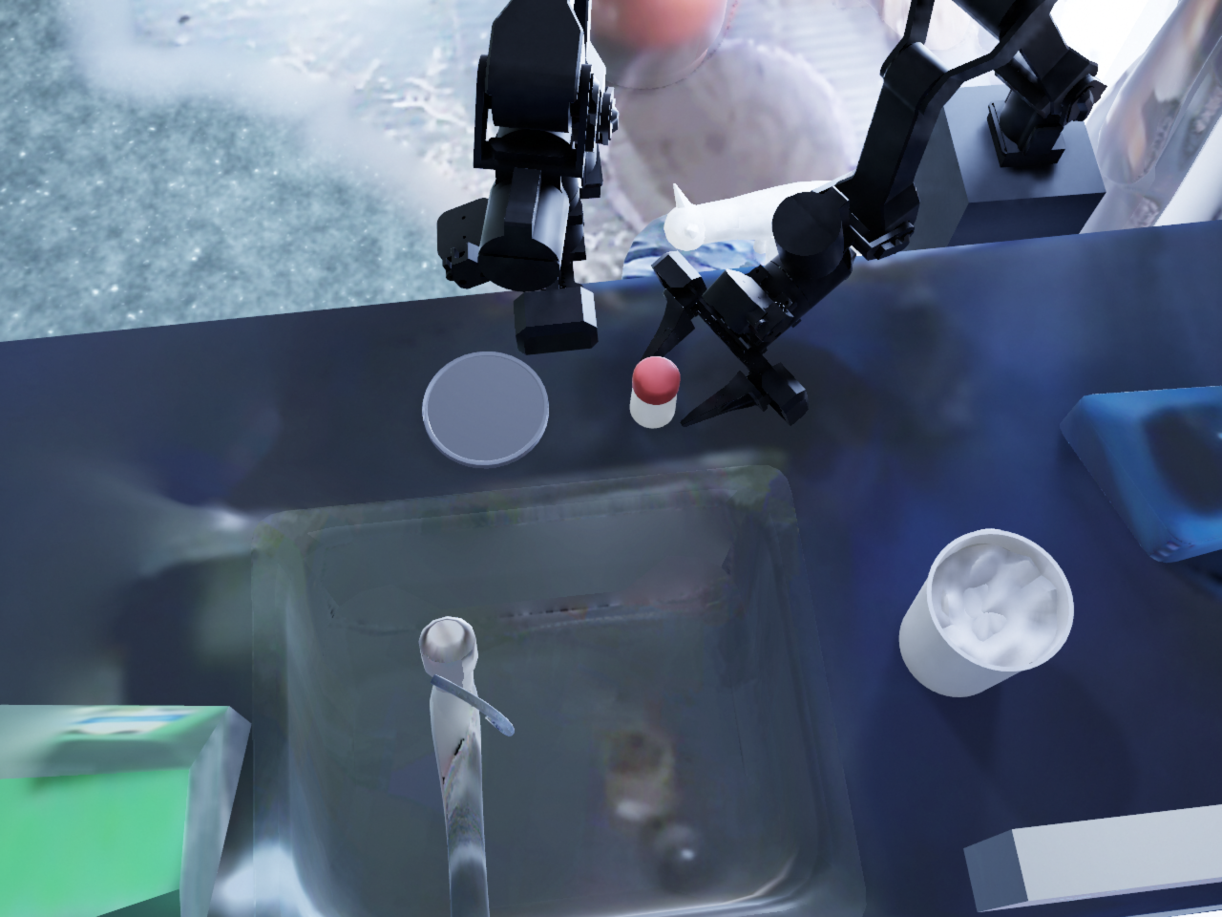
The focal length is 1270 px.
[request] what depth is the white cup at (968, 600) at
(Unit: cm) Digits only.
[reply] 99.5
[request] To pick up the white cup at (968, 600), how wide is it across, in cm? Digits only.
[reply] 10.9
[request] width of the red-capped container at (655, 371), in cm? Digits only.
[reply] 4.3
